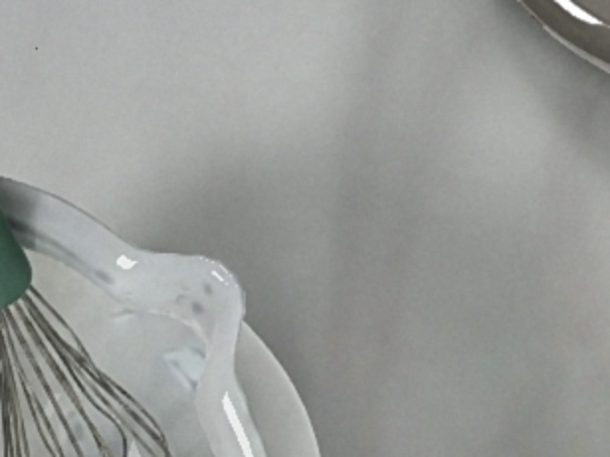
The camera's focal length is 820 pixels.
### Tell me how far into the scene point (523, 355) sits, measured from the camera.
282 millimetres

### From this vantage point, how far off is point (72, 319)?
324 millimetres

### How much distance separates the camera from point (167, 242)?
342 millimetres

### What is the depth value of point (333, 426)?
310 millimetres

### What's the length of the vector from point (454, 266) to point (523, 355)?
39 millimetres

